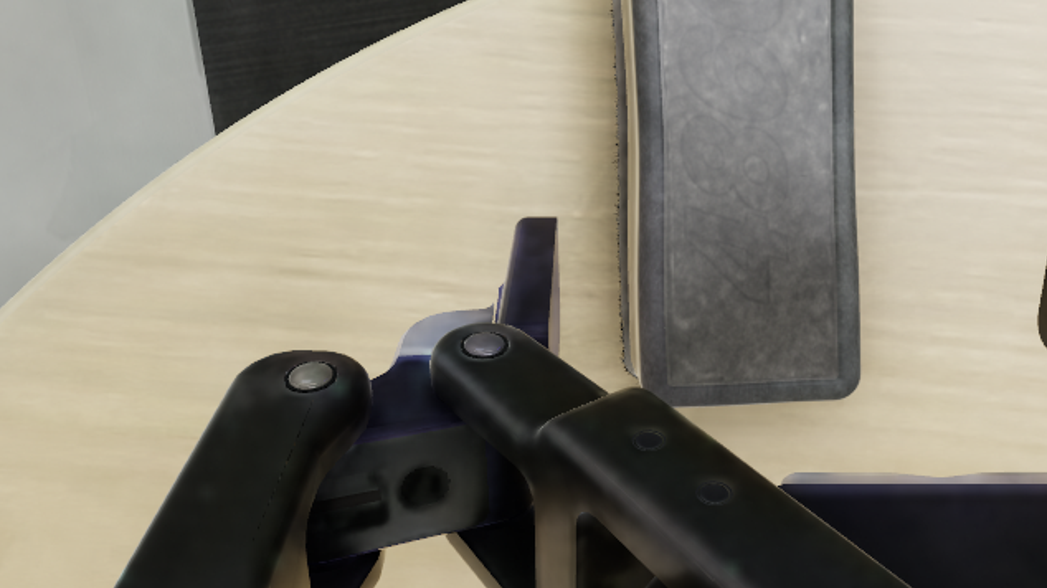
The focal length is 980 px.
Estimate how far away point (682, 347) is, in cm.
21.1
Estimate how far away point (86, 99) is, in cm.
68.0
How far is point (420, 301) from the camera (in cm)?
23.9
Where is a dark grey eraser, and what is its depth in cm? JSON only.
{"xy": [747, 40], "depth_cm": 20.7}
